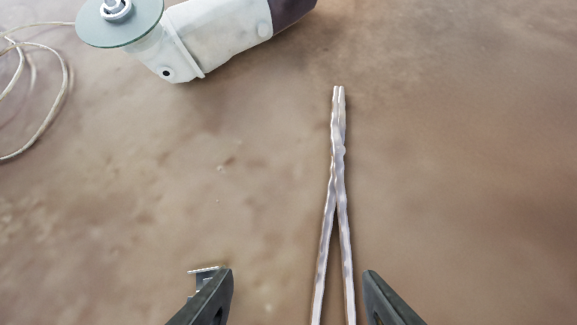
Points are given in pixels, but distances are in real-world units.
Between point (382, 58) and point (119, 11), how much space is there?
1.029 feet

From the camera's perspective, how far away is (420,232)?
19.1cm

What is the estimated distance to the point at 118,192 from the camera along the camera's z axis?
0.721 ft

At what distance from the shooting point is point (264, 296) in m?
0.18

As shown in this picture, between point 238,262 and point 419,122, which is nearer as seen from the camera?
point 238,262

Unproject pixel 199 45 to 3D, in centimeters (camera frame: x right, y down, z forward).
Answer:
(-10.9, -14.3, 21.5)

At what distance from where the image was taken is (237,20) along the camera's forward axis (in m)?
0.22

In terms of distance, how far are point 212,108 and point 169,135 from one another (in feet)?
0.23

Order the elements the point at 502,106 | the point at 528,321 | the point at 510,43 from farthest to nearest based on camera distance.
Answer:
the point at 510,43 → the point at 502,106 → the point at 528,321

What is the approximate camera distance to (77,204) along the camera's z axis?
218mm

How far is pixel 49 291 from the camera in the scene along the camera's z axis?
193mm

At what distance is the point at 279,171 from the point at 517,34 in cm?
39.1

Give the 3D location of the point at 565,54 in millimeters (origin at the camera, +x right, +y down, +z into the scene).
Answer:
(376, -146, 238)

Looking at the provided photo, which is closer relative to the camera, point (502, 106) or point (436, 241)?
point (436, 241)

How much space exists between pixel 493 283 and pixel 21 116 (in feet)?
2.08

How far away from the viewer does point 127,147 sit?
23.6 cm

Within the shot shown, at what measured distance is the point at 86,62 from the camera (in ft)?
0.92

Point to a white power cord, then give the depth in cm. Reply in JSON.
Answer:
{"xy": [15, 79], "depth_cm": 25.5}
